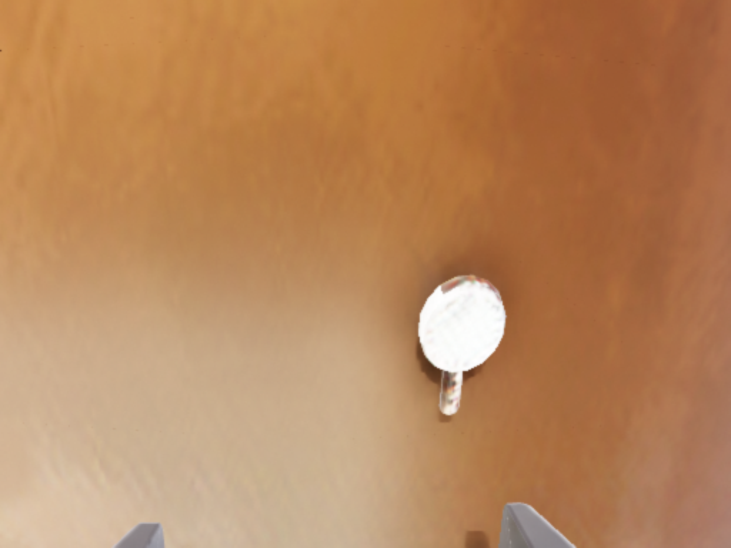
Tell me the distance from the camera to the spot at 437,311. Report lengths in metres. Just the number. 0.115
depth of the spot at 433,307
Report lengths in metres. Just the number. 0.115
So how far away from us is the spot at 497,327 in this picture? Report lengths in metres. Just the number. 0.116
